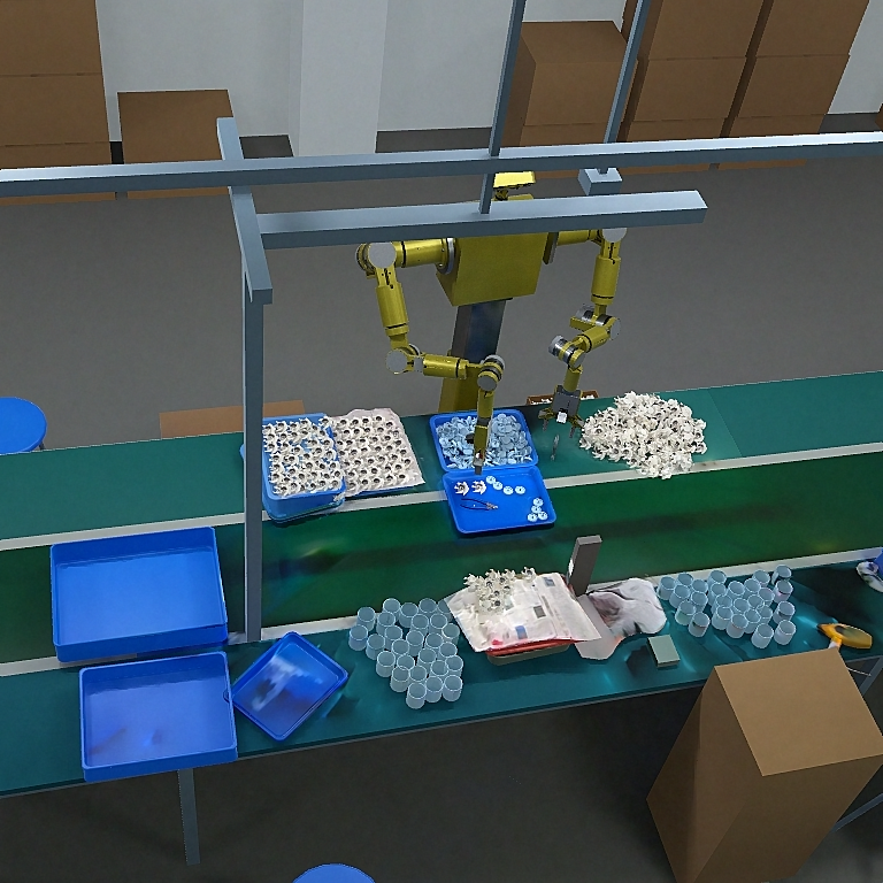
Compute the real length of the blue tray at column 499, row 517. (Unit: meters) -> around 0.34 m
